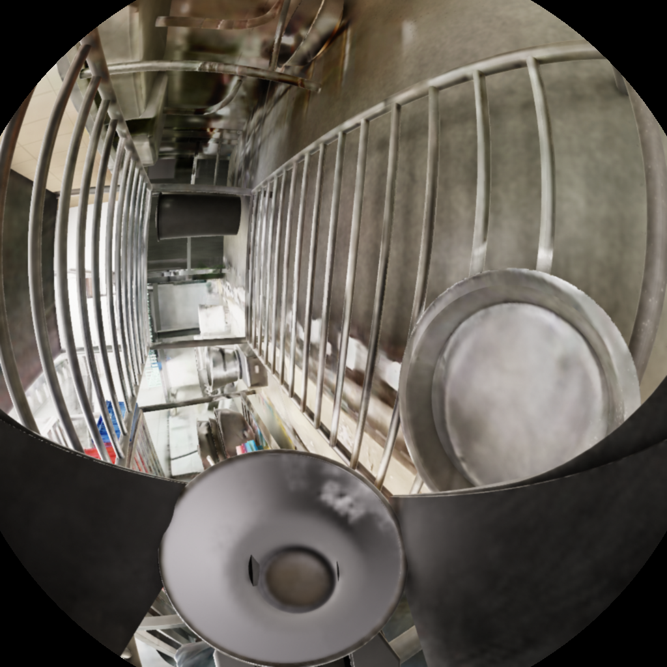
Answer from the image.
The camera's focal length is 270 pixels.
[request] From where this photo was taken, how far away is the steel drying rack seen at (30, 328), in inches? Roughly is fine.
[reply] The depth of the steel drying rack seen at (30, 328) is 19 inches.
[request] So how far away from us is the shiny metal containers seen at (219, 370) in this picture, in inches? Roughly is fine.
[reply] The camera sees the shiny metal containers seen at (219, 370) at a depth of 51 inches.
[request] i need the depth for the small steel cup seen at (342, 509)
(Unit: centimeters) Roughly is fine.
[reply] The small steel cup seen at (342, 509) appears at a camera distance of 7 centimeters.
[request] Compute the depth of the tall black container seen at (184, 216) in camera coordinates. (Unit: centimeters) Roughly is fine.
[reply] In this image, the depth of the tall black container seen at (184, 216) is roughly 146 centimeters.
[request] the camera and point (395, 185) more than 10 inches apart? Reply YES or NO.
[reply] YES
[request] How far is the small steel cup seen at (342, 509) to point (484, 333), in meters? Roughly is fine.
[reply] Straight-line distance, the small steel cup seen at (342, 509) to point (484, 333): 0.24 meters.
